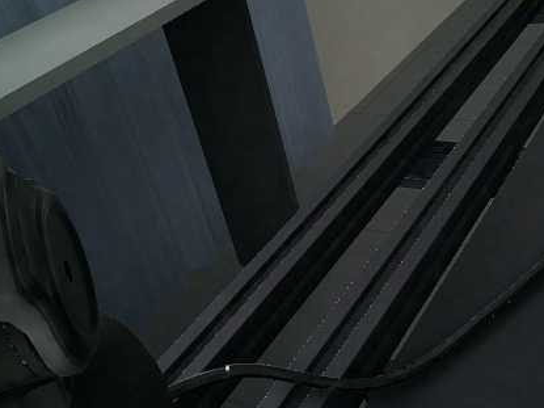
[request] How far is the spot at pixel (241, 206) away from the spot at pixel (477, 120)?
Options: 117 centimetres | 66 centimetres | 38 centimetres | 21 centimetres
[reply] 117 centimetres
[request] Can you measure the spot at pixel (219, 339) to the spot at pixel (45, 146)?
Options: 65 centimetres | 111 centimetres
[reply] 111 centimetres
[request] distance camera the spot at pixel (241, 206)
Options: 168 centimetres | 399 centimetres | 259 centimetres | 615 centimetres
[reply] 168 centimetres
